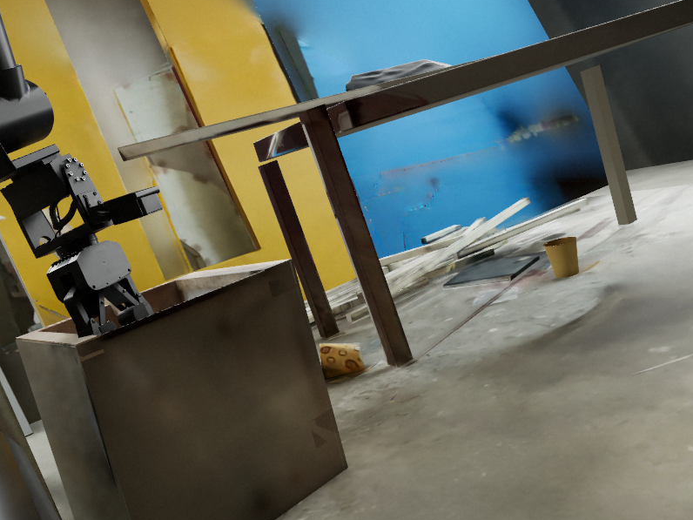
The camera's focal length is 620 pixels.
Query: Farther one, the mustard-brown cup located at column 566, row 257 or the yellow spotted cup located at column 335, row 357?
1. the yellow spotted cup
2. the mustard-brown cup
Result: 2
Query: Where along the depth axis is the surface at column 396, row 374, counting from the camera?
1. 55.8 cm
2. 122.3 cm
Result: 2
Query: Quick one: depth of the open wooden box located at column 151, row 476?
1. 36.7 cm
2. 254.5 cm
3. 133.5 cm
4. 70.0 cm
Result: 4
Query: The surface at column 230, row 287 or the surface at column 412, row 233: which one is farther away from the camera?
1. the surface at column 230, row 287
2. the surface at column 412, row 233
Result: 2
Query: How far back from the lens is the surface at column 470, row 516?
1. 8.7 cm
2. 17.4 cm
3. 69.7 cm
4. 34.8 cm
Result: 3
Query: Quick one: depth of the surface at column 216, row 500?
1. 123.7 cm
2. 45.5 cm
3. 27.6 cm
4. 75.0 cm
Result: 4
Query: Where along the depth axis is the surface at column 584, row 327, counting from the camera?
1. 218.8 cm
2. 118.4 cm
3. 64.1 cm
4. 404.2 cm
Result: 2
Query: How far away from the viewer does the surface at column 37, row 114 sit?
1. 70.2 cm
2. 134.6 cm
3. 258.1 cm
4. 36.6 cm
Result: 1
